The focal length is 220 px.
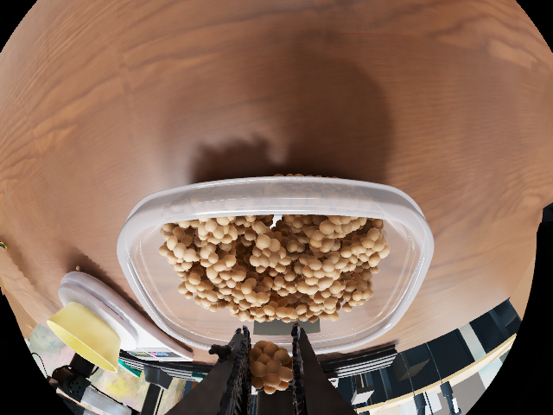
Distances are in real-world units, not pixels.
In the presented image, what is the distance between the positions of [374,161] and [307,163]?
4.9 centimetres

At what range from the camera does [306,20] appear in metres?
0.099

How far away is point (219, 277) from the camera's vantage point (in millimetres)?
122

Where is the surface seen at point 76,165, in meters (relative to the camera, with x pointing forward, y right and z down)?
(0.140, -0.186, -0.039)

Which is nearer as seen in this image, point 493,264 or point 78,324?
point 78,324

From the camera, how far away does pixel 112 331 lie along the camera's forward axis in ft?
0.641

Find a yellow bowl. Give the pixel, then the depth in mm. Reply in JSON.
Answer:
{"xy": [70, 330], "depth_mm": 140}

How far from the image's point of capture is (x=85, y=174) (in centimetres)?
14.4

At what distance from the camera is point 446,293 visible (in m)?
0.219

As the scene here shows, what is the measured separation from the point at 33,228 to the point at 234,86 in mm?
358

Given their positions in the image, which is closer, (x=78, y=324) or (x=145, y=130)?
(x=145, y=130)

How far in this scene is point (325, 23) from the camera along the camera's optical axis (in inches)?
3.94

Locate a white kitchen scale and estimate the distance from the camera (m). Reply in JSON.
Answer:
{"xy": [103, 298], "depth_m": 0.189}

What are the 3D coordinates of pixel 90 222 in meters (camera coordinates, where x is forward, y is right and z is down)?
(0.168, -0.193, 0.016)

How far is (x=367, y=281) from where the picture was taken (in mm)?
141

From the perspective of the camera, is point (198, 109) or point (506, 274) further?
point (506, 274)

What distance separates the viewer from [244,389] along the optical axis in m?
0.069

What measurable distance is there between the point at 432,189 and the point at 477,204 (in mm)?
76

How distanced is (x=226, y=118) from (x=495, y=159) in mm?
249
